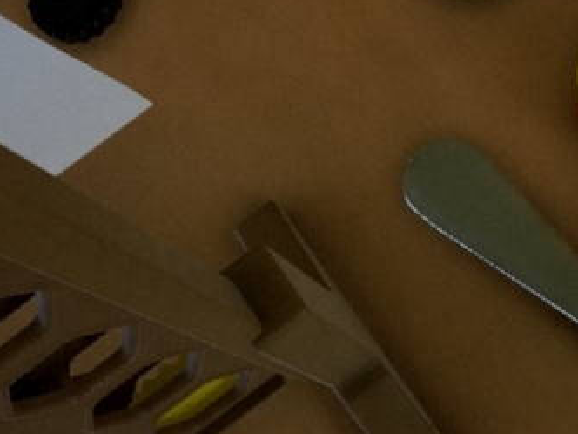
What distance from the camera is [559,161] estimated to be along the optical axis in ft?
1.034

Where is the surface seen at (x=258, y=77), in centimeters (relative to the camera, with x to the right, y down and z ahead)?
(-0.9, -4.3, 34.9)

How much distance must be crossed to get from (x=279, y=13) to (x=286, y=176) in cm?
5.3

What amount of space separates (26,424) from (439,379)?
0.445ft

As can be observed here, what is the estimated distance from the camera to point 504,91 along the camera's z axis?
32.5 centimetres

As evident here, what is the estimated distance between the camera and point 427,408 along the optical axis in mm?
309

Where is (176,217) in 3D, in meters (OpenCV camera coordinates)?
(-0.034, 0.000, 0.345)

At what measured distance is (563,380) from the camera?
0.300 metres

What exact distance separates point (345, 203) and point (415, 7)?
62 mm

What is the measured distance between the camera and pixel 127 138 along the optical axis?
35.7cm

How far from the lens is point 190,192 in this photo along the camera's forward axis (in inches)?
13.62

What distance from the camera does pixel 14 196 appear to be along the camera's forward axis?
0.145m

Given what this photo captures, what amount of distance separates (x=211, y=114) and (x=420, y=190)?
0.235 ft

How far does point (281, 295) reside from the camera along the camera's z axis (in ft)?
0.784
